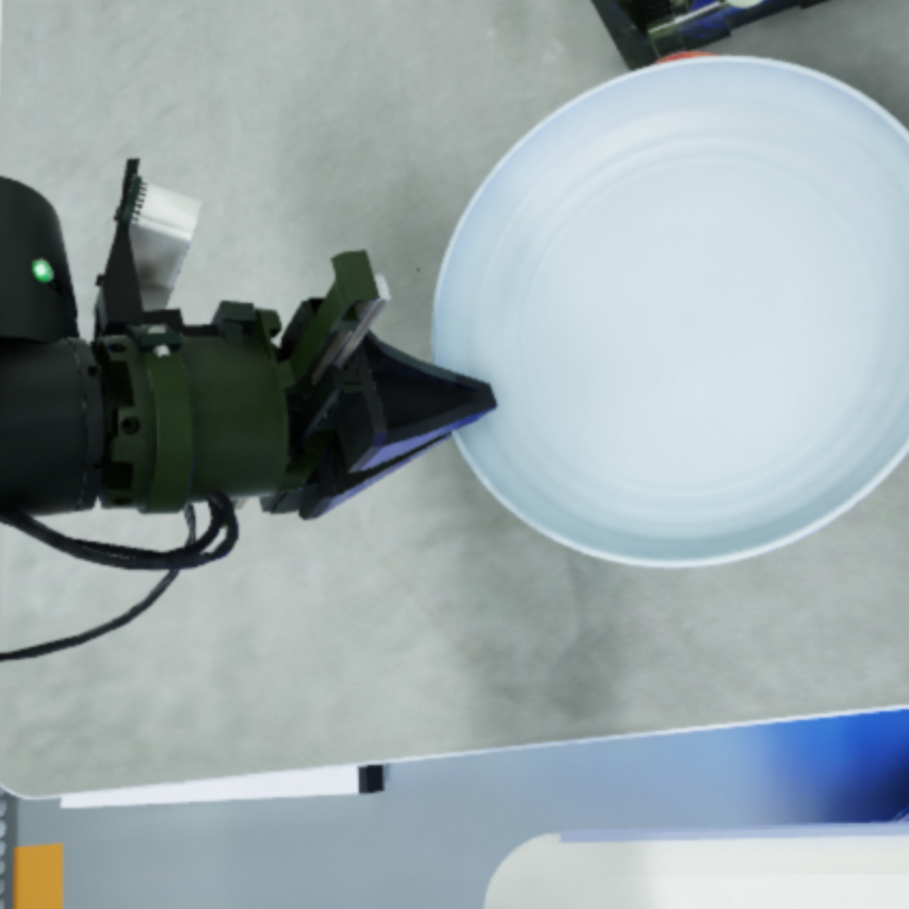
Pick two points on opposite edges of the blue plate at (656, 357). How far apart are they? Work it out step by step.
Real span ≈ 19.4 cm
Edges: (635, 71), (766, 552)
Span in the image = √((766 - 635)² + (552 - 71)²) = 499 px
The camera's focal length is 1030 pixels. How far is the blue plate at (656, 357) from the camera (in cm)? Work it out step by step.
Distance = focal length × real span / span in the image = 1030 × 19.4 / 499 = 40.0 cm
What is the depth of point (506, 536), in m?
0.50
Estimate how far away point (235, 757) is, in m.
0.54
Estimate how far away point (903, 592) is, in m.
0.42
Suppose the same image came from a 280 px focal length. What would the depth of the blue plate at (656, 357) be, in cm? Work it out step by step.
Distance = focal length × real span / span in the image = 280 × 19.4 / 499 = 10.9 cm
